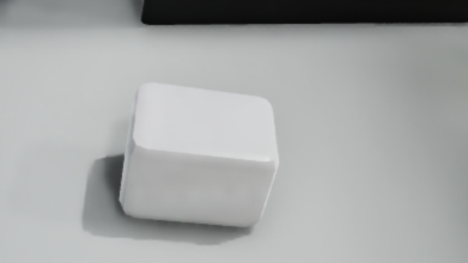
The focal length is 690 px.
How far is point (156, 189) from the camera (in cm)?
18.1
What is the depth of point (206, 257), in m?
0.19
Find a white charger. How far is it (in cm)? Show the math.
Pixel: (192, 144)
Endpoints: (125, 147), (277, 167)
Apparent size = √((277 - 125)² + (167 - 147)²) = 153 px
True size ≈ 3.9 cm
Depth = focal length · true size / apparent size = 690 · 3.9 / 153 = 17.6 cm
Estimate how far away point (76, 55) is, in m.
0.24
